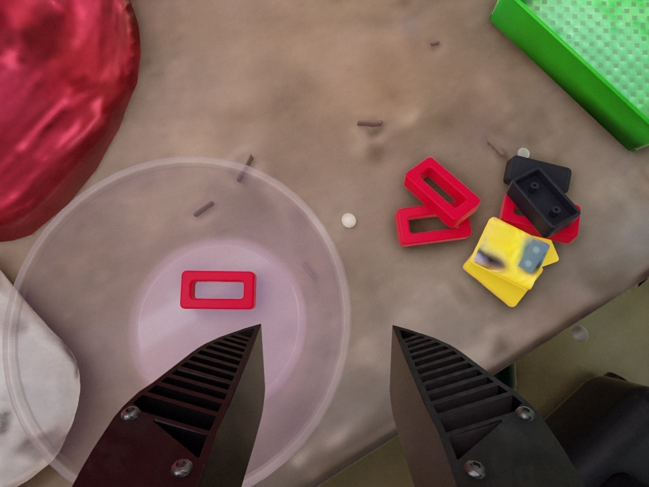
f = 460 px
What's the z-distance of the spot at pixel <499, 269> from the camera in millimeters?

The distance between the lens and the spot at pixel <499, 269> is 281 millimetres.

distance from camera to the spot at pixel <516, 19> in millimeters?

In camera coordinates, the spot at pixel <516, 19> has a depth of 306 millimetres.

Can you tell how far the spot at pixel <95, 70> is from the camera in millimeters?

The distance between the lens and the spot at pixel <95, 70> is 281 millimetres.

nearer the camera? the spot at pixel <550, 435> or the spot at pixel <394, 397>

Of the spot at pixel <550, 435> and the spot at pixel <394, 397>, nearest the camera position is the spot at pixel <550, 435>.

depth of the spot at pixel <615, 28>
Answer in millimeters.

The z-distance from the camera to the spot at pixel <615, 28> is 321 millimetres.

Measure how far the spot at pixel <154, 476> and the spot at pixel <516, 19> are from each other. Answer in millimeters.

The vector from the spot at pixel <154, 476> to the spot at pixel <516, 19> has a length of 335 millimetres.

